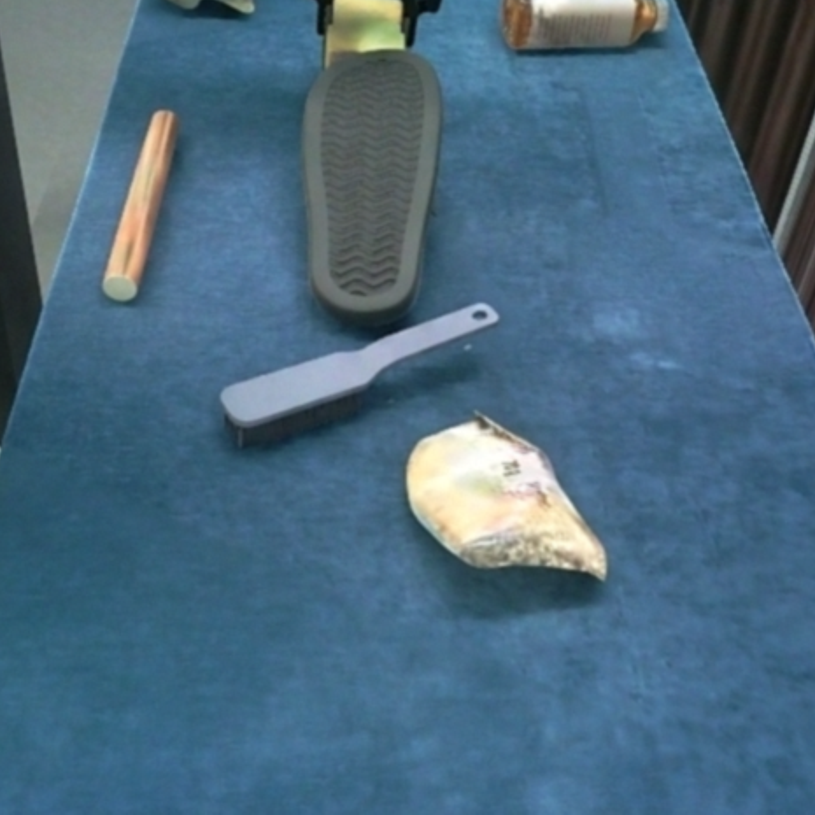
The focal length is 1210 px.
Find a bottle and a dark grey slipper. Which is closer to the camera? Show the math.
Bottle: pixel (574, 9), depth ~ 126.2 cm
Dark grey slipper: pixel (398, 123), depth ~ 98.1 cm
Comparison: 98.1 < 126.2
Answer: dark grey slipper
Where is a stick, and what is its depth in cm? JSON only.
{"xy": [146, 193], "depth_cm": 95.7}
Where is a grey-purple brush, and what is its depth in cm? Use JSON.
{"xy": [319, 379], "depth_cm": 82.4}
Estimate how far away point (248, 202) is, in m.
1.011
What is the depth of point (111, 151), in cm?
103.7
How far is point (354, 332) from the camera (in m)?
0.909
